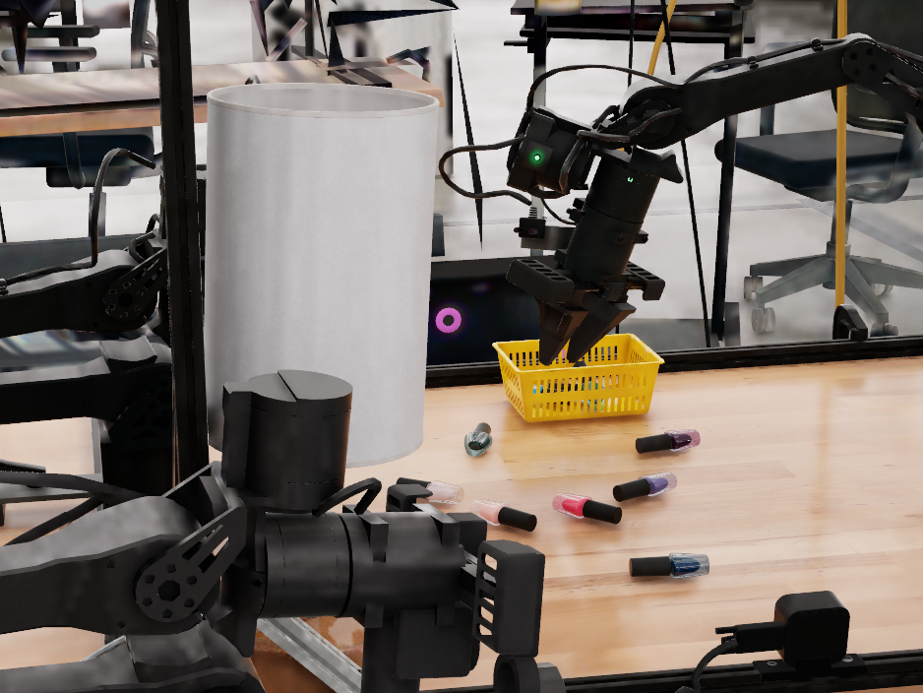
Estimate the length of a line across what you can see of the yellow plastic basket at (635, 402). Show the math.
Physical size ≈ 15.9 cm
Edge pixels: (503, 383), (657, 372)
Apparent size = √((657 − 503)² + (383 − 372)²) = 154 px
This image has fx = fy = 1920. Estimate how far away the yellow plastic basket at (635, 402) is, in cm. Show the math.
Depth = focal length × physical size / apparent size = 1920 × 15.9 / 154 = 198.2 cm
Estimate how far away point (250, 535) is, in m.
1.020
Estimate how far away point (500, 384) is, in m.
2.059
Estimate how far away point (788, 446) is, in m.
1.836
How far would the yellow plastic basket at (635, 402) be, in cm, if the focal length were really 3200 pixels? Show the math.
Depth = focal length × physical size / apparent size = 3200 × 15.9 / 154 = 330.4 cm
